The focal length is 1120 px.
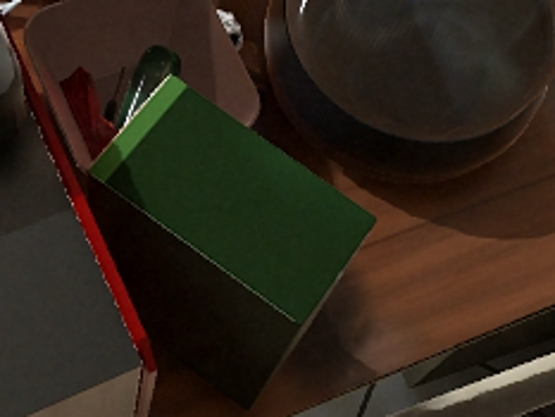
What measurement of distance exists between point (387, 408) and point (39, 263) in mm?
990

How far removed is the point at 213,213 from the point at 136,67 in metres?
0.196

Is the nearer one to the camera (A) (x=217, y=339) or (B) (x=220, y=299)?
(B) (x=220, y=299)

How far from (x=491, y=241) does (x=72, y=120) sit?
0.771 ft

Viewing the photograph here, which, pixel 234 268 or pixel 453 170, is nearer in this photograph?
pixel 234 268

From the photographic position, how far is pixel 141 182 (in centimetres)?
42.3

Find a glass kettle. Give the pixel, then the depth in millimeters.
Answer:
[413,46], 500 millimeters

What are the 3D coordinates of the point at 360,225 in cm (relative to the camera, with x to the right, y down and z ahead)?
(3.2, 0.6, 43.0)

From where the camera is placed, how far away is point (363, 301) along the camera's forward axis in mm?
590

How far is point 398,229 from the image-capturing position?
607 millimetres

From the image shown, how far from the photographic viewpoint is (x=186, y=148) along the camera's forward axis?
43.0 centimetres

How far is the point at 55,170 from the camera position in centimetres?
39.7

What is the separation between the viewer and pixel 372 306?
0.589 metres

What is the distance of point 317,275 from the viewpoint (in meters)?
0.420

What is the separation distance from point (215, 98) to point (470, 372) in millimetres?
850

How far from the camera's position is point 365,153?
1.915ft

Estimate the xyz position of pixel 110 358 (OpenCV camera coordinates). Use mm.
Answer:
(-56, 50, 376)

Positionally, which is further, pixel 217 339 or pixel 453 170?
pixel 453 170
